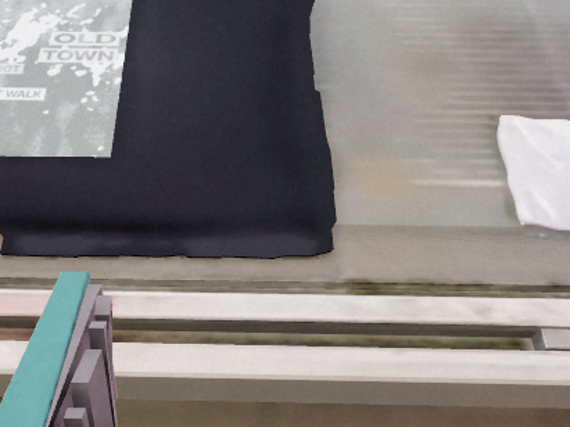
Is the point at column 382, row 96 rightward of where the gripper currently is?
yes
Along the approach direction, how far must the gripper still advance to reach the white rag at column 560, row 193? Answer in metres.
0.296 meters
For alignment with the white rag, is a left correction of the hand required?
no
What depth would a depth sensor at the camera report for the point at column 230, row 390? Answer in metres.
0.334 meters
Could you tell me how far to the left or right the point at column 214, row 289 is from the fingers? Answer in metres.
left 0.024 meters
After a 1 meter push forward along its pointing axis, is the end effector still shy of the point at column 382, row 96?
no
